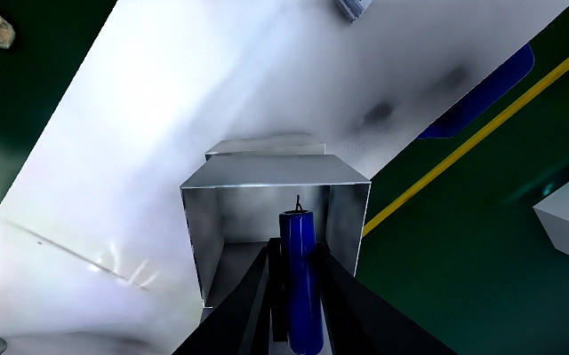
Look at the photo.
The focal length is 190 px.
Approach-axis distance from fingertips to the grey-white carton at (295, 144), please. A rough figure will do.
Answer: 9 centimeters.
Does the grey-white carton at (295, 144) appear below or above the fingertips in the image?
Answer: Above.
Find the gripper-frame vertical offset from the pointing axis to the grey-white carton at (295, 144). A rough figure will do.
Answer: 4 centimeters up.
